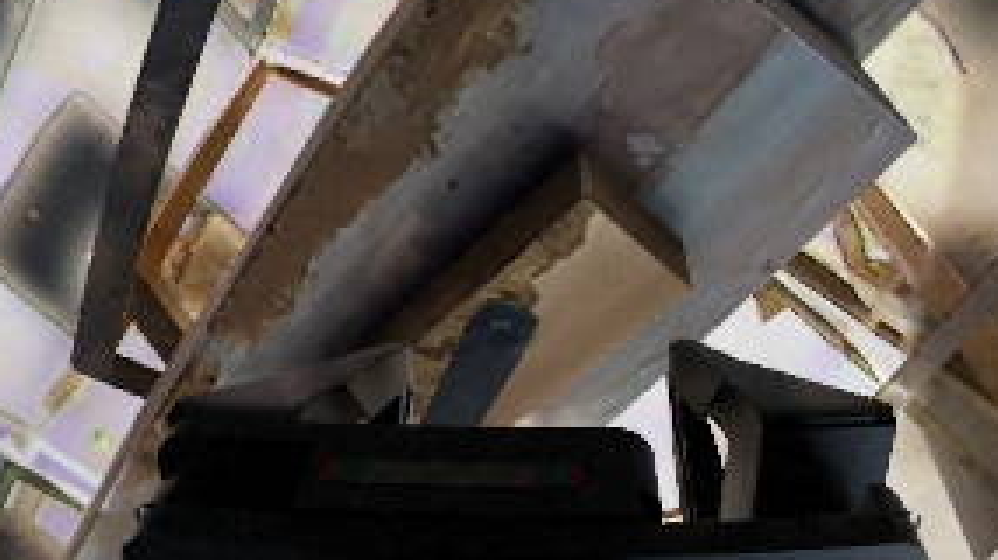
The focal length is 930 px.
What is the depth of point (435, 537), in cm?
10.5
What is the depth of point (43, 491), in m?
1.40
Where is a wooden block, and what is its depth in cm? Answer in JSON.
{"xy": [600, 285], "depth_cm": 33.2}
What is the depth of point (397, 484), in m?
0.11
